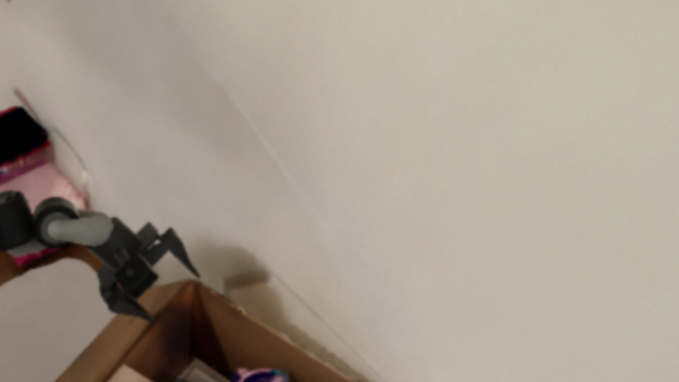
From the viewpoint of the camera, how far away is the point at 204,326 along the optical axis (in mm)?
1072

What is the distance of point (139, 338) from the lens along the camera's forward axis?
922 mm

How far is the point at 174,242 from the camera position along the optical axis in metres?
0.89

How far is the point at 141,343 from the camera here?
93.4 cm

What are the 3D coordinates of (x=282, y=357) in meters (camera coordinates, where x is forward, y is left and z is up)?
(1.004, 0.088, -0.250)

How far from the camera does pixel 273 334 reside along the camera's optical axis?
3.202 ft

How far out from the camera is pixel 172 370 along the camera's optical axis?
1127 mm

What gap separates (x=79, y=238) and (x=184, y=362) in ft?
1.36

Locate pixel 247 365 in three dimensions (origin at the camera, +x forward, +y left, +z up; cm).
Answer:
(108.0, 15.0, -28.4)

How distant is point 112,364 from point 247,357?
241mm

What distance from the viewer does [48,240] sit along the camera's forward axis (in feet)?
2.69

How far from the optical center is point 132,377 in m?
0.89

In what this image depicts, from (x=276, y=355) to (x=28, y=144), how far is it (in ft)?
2.61

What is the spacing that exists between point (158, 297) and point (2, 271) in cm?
58.2
